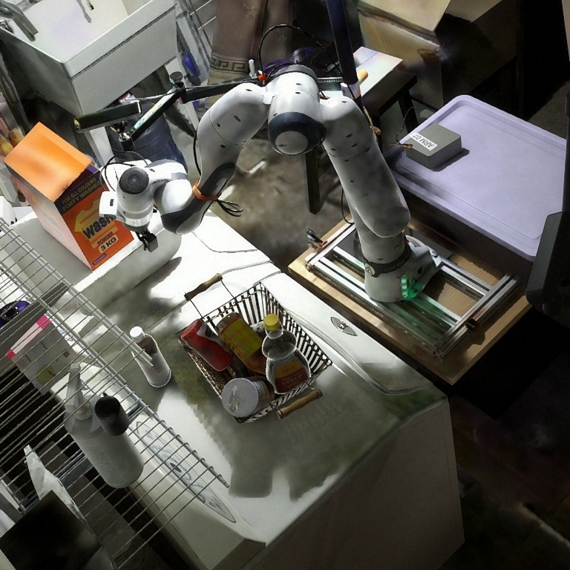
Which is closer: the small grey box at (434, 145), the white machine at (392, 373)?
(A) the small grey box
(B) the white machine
(B) the white machine
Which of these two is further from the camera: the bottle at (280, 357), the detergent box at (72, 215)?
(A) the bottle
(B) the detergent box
(B) the detergent box
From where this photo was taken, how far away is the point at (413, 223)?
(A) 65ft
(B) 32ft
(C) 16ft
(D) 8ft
(D) 8ft
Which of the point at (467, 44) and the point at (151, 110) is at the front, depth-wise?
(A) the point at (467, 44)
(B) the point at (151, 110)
(B) the point at (151, 110)
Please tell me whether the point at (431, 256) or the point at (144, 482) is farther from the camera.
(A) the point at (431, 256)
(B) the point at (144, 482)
(A) the point at (431, 256)
